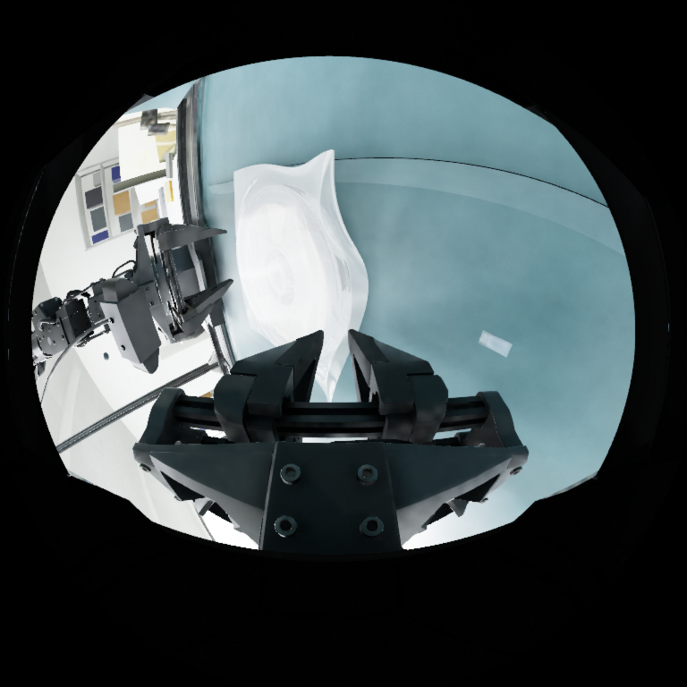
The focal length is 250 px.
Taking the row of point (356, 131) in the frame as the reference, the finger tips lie below it.
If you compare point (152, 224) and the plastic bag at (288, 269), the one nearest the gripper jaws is the plastic bag.
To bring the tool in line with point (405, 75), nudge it right.
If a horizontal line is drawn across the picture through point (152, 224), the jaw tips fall below it.
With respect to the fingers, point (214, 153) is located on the left.
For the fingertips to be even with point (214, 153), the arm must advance 23.8 centimetres.
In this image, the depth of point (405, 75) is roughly 7.3 centimetres.
